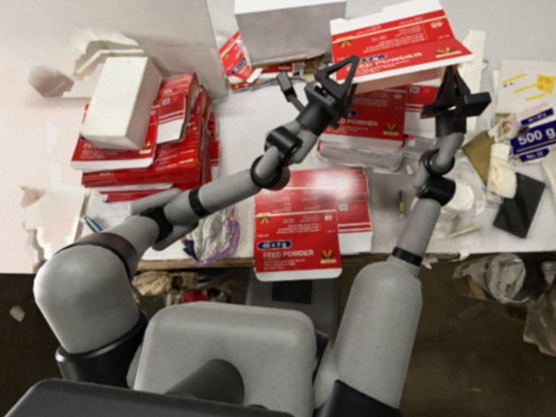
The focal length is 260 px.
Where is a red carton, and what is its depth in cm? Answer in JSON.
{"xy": [304, 253], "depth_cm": 71.4}
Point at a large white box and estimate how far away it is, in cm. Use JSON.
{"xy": [93, 1], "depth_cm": 65.3}
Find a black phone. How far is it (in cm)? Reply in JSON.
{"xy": [526, 200], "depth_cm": 70.9}
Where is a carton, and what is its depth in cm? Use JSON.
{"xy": [168, 118], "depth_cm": 70.2}
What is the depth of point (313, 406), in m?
0.278
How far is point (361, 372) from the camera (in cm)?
27.3
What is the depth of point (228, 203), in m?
0.521
